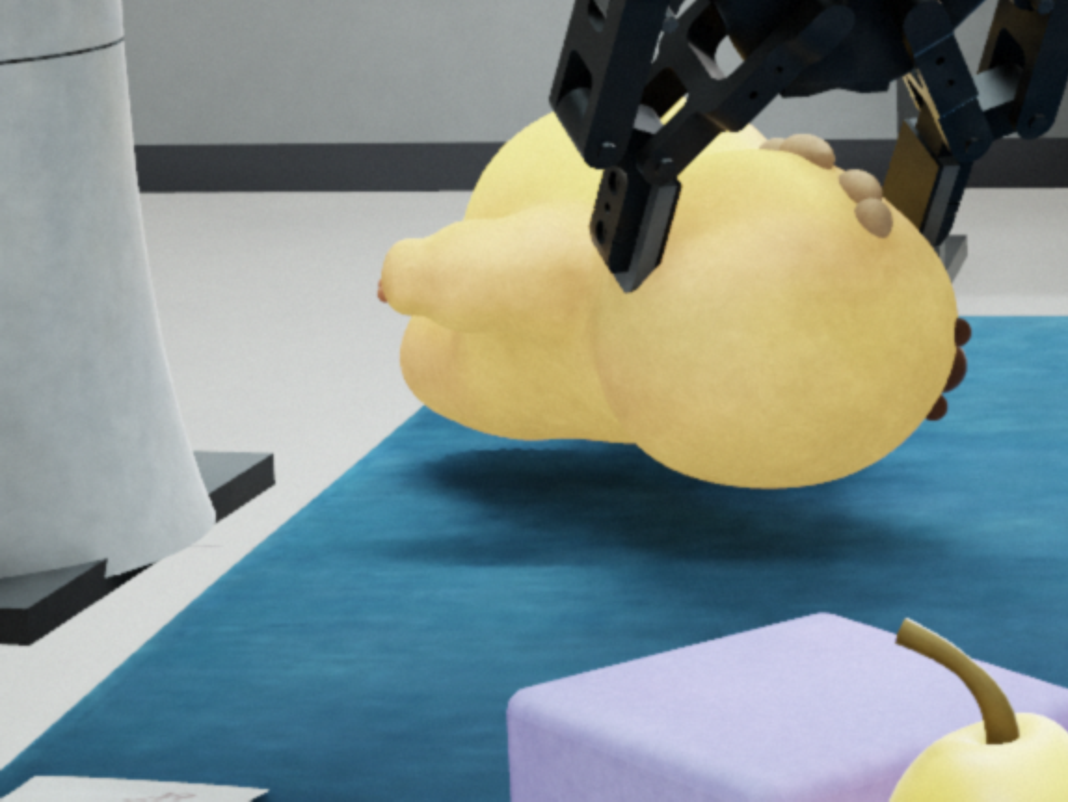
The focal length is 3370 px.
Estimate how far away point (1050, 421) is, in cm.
106.8
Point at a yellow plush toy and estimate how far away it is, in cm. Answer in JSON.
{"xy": [750, 296], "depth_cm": 87.0}
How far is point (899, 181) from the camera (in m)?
0.924
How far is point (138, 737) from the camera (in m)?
0.784
